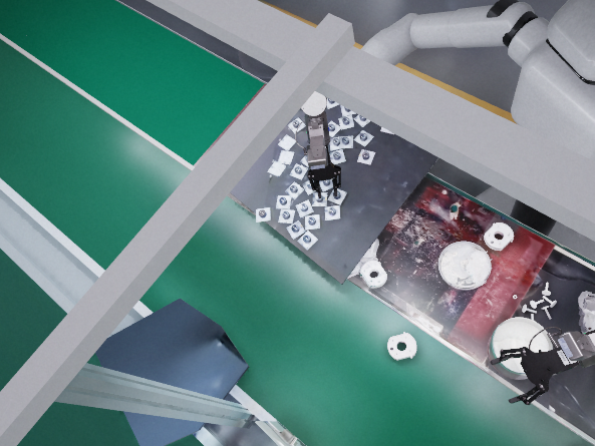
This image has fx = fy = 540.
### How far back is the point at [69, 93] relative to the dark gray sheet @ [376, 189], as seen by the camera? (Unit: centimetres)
47

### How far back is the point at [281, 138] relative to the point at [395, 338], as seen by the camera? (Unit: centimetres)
27

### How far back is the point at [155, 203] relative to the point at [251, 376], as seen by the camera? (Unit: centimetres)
27

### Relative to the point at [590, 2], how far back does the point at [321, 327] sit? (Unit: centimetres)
59

